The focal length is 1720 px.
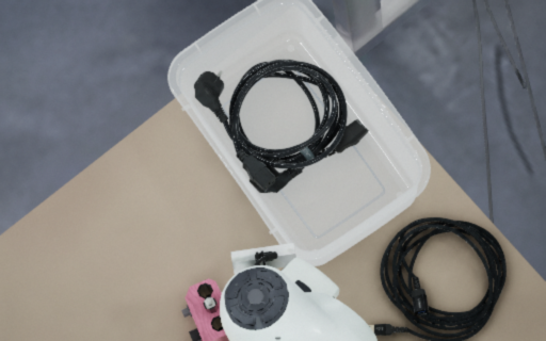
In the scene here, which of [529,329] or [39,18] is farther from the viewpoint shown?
[39,18]

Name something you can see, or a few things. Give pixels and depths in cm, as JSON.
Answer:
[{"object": "black power cable coil", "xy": [206, 88], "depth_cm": 222.3}, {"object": "thin black cable coil", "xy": [498, 280], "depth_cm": 218.1}]

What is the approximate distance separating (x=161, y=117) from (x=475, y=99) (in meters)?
1.028

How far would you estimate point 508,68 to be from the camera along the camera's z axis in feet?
10.481

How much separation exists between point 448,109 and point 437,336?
1.067 meters

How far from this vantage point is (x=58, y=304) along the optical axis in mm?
2234

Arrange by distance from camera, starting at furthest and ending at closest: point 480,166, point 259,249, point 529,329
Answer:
point 480,166
point 529,329
point 259,249

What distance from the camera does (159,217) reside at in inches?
88.87

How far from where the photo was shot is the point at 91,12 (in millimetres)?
3307

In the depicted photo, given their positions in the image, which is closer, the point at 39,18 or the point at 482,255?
the point at 482,255

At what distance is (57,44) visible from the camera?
129.68 inches

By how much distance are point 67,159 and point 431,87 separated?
693 millimetres

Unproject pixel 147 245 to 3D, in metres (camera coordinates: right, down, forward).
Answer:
(-0.164, 0.098, 2.247)

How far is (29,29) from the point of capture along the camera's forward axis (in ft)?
10.855

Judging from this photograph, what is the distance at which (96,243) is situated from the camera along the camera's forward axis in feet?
7.396

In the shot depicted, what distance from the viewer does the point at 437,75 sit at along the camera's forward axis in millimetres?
3204

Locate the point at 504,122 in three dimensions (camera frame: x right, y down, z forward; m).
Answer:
(0.427, -0.089, 3.165)

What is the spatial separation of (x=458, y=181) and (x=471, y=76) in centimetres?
20.7
